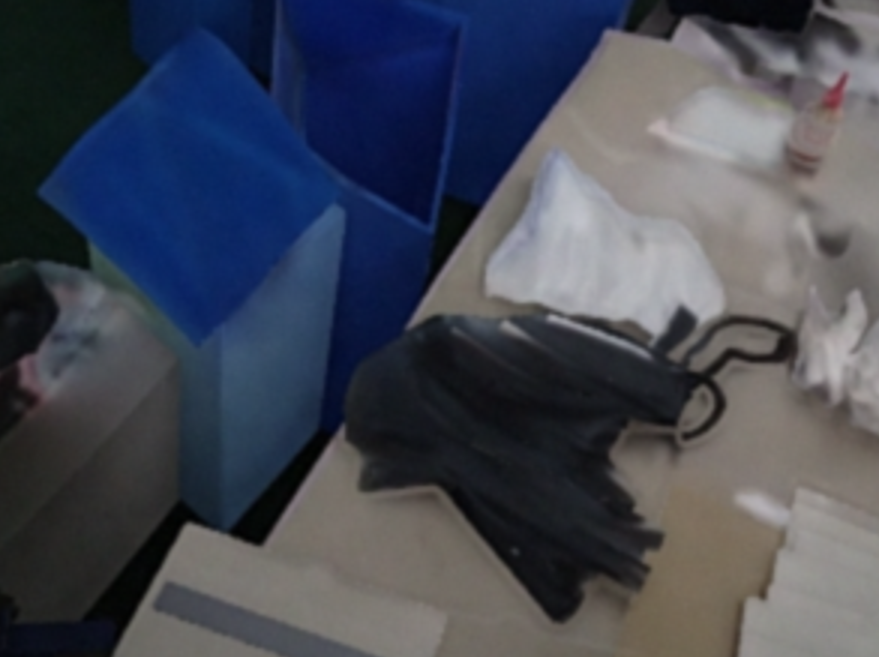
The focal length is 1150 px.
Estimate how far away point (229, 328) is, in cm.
157.0
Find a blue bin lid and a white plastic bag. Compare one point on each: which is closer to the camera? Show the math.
Blue bin lid: pixel (148, 196), depth: about 162.0 cm
White plastic bag: pixel (628, 259), depth: about 147.0 cm
Compare the depths: 147.0 < 162.0
Answer: white plastic bag
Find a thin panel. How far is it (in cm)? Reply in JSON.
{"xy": [211, 619], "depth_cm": 110.1}
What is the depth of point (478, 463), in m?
1.250
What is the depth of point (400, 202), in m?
2.323
